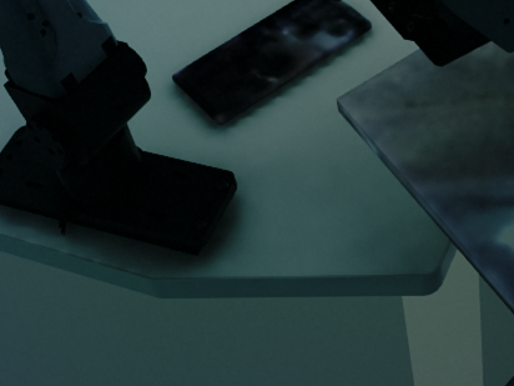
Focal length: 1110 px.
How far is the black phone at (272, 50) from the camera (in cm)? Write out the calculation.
Physical span ≈ 16.8 cm
Edges: (194, 101), (347, 3)
Apparent span = √((347 - 194)² + (101 - 3)²) = 182 px
Distance from the camera = focal length × physical span / apparent span = 1110 × 16.8 / 182 = 102.5 cm
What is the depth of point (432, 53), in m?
0.55
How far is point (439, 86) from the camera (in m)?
0.76
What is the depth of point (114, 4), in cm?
104.2
